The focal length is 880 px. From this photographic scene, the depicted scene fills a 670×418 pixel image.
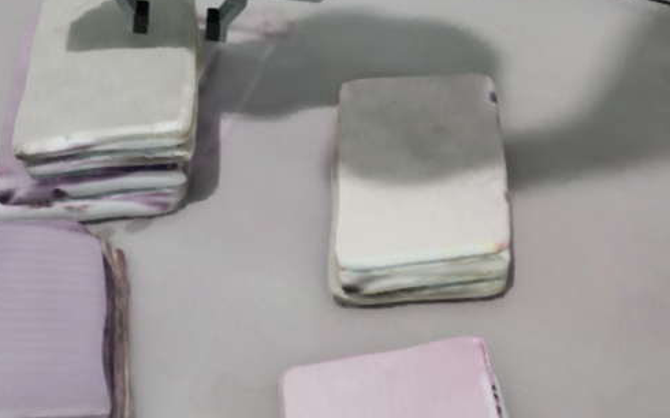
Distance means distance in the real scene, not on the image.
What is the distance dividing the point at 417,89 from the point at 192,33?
16.8 centimetres

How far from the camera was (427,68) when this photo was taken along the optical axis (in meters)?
0.716

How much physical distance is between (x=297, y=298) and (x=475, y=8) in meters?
0.338

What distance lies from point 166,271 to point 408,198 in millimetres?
167

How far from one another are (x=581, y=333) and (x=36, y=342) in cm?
32.1

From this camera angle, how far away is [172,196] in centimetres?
61.3

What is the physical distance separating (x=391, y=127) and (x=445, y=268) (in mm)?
126

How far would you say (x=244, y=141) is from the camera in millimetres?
668

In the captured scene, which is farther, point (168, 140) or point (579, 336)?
point (168, 140)

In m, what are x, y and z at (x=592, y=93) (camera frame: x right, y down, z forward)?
(0.202, -0.091, 0.689)

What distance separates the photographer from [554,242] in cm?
59.1

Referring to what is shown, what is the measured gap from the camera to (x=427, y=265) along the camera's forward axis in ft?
1.794

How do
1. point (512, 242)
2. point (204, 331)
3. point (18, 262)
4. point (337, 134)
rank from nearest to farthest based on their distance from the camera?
point (18, 262) < point (204, 331) < point (512, 242) < point (337, 134)

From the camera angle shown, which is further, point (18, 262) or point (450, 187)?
point (450, 187)

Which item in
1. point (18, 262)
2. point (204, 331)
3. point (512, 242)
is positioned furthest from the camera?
point (512, 242)

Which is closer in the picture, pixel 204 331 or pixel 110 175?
pixel 204 331

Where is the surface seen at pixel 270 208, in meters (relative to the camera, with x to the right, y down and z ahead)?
(-0.045, 0.000, 0.622)

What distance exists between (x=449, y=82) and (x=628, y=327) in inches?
8.72

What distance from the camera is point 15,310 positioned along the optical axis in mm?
503

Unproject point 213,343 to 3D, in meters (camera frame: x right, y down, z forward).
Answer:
(-0.075, 0.084, 0.549)

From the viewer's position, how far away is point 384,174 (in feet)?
1.946

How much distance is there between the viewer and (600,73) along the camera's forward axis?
70.5 cm

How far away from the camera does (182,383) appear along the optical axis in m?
0.531
